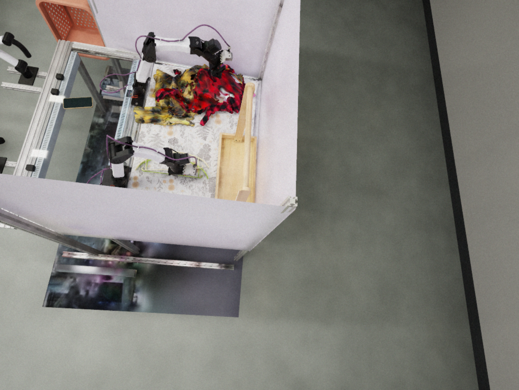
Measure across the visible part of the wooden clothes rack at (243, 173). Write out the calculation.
Physical size ≈ 23.6 cm
Edges: (219, 140), (256, 142)
Size in pixels = √((256 - 219)² + (142 - 140)²) = 37 px
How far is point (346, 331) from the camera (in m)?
2.500
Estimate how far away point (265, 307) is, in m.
2.443
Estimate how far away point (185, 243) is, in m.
1.741
